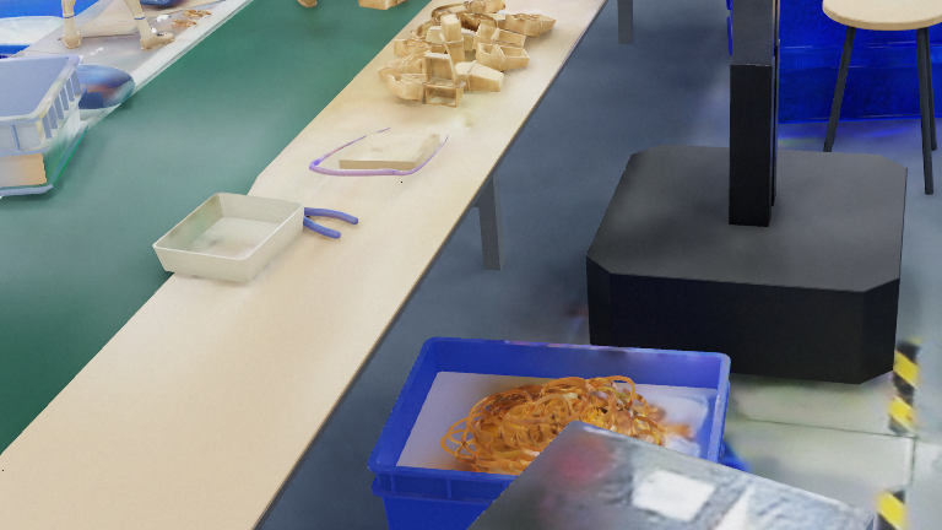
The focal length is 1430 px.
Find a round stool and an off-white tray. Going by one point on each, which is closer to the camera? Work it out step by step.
Round stool: pixel (876, 17), depth: about 332.4 cm
Off-white tray: pixel (210, 236), depth: about 200.7 cm
Comparison: 200.7 < 332.4
Closer: off-white tray
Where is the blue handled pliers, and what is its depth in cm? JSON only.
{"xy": [336, 236], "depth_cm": 196.8}
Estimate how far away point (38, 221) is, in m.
2.124
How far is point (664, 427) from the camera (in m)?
2.508
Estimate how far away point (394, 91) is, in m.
2.373
